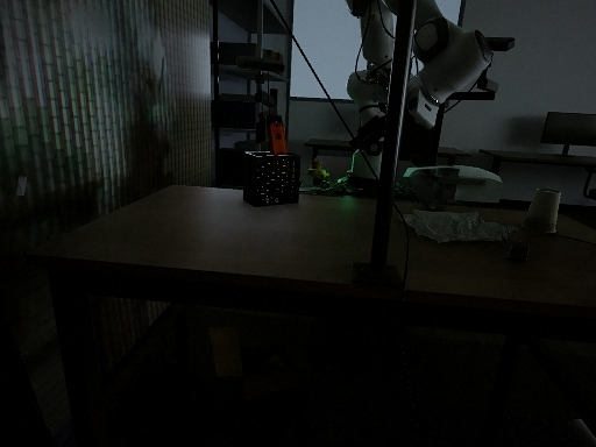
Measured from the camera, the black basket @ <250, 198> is one thousand nine millimetres away.
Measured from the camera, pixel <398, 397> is one thousand five hundred forty-three millimetres away.
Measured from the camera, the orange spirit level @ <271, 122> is one thousand thirty-eight millimetres away.
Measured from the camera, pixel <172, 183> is one thousand seven hundred thirty-two millimetres away.
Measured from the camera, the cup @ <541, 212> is nine hundred four millimetres away.
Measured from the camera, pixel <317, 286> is five hundred ninety-five millimetres away.
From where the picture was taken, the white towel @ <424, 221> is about nine hundred fourteen millimetres away.
